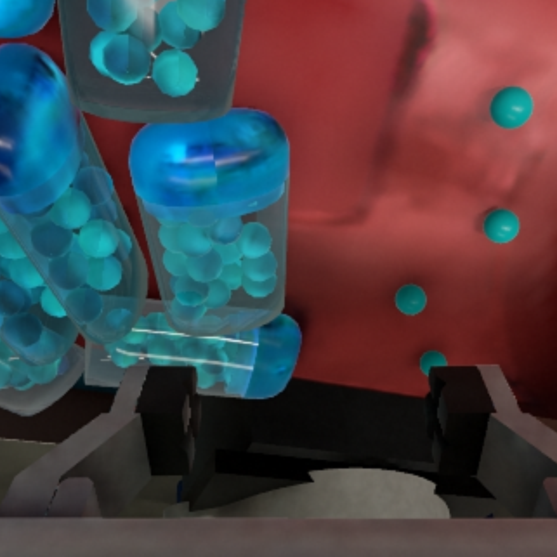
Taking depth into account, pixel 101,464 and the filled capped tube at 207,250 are 6.2cm apart.
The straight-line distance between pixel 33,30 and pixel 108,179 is 3.9cm.
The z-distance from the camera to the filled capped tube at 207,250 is 15.4cm.
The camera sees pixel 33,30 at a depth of 11.7cm.
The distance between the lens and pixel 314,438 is 29.8cm.
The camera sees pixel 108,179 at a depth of 14.8cm.
